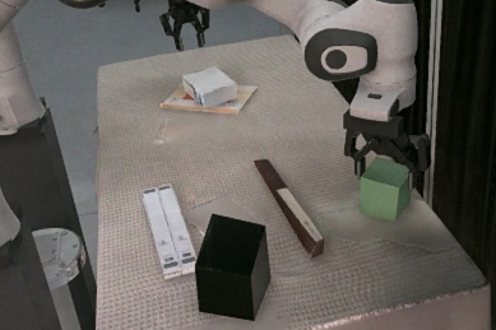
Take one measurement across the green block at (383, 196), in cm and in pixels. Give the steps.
Real size ≈ 10.4 cm
Edge pixels: (378, 217), (392, 161)
Size in the image = √((392 - 378)² + (217 - 161)²) = 58 px
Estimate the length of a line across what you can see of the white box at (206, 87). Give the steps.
Real size ≈ 11.7 cm
Edge pixels: (188, 93), (231, 80)
Size in the image = √((231 - 188)² + (93 - 80)²) = 45 px
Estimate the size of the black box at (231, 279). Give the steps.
Real size ≈ 14.5 cm
Edge pixels: (224, 315), (243, 220)
Size in the image = √((243 - 224)² + (315 - 220)²) = 97 px
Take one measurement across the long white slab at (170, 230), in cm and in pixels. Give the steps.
Real size ≈ 6.0 cm
Edge pixels: (153, 235), (186, 226)
Size in the image = √((186 - 153)² + (235 - 226)²) = 34 px
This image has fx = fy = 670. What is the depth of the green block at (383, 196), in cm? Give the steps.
Distance from the camera = focal length × real size / size in the image = 670 × 10.4 / 58 = 120.1 cm
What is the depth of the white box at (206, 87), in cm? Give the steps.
Distance from the camera = focal length × real size / size in the image = 670 × 11.7 / 45 = 174.2 cm
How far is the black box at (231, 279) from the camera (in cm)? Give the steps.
Distance from the camera = focal length × real size / size in the image = 670 × 14.5 / 97 = 100.2 cm
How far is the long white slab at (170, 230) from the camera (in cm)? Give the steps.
Distance from the camera = focal length × real size / size in the image = 670 × 6.0 / 34 = 118.2 cm
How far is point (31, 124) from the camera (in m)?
1.599
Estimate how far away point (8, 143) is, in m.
1.613
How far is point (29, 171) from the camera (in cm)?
165.7
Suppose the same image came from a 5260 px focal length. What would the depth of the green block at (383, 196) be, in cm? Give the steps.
Distance from the camera = focal length × real size / size in the image = 5260 × 10.4 / 58 = 943.2 cm
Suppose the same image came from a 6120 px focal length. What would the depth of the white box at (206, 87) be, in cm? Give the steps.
Distance from the camera = focal length × real size / size in the image = 6120 × 11.7 / 45 = 1591.2 cm
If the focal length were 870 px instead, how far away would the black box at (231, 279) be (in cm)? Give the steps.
Distance from the camera = focal length × real size / size in the image = 870 × 14.5 / 97 = 130.1 cm
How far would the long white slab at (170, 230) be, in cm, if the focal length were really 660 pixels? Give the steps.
Distance from the camera = focal length × real size / size in the image = 660 × 6.0 / 34 = 116.5 cm
